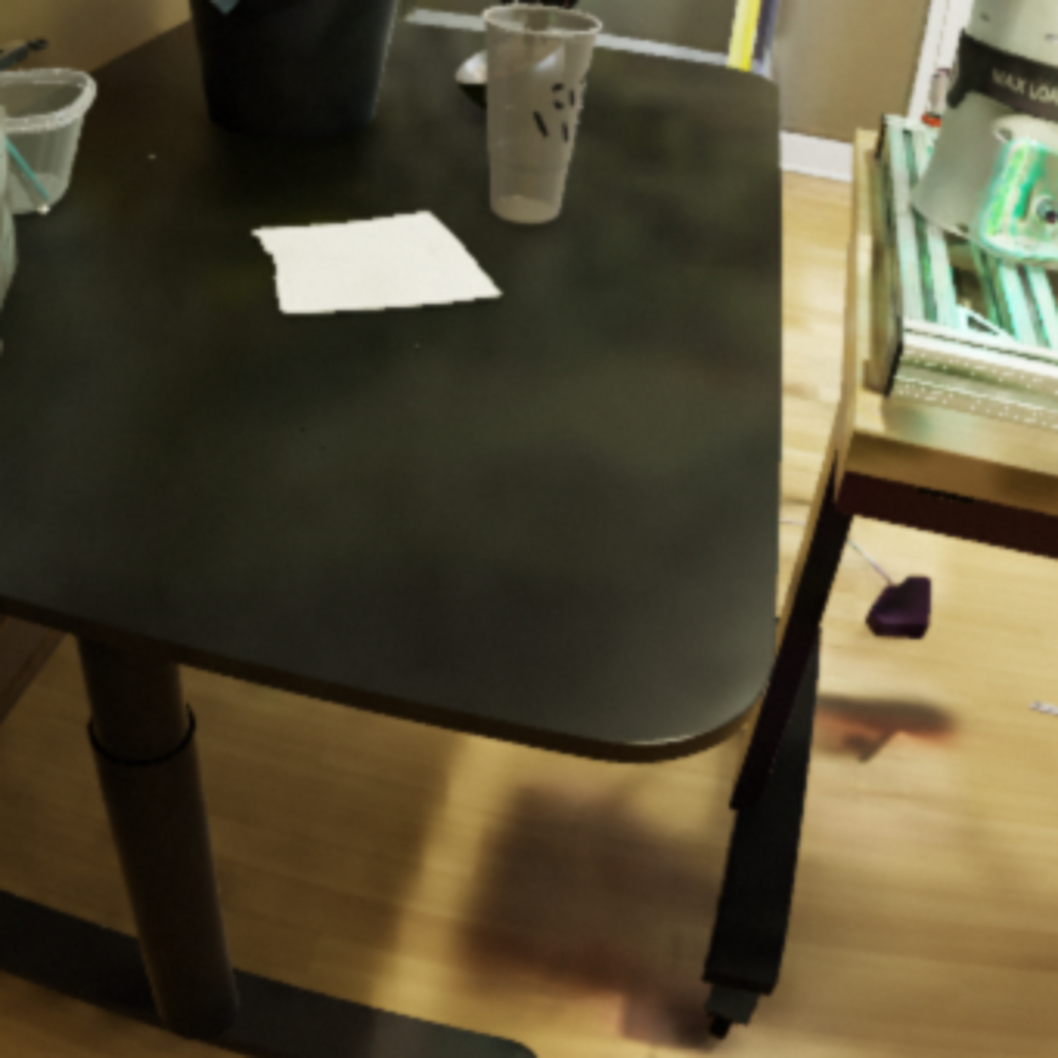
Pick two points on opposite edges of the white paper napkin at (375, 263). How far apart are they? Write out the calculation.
Real size ≈ 15.6 cm
Edge pixels: (276, 274), (467, 253)
Size in the image = √((467 − 276)² + (274 − 253)²) = 192 px
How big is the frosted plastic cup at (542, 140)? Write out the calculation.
Real size ≈ 18.7 cm
Edge pixels: (542, 6), (542, 222)
Size in the image = 222 − 6 = 216 px
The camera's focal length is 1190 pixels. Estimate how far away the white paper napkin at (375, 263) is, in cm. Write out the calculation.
Depth = focal length × real size / size in the image = 1190 × 15.6 / 192 = 96.7 cm
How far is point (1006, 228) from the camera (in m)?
0.80
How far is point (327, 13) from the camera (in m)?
1.08
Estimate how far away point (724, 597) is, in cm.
61.0
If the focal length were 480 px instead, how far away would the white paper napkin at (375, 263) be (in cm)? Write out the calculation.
Depth = focal length × real size / size in the image = 480 × 15.6 / 192 = 39.0 cm
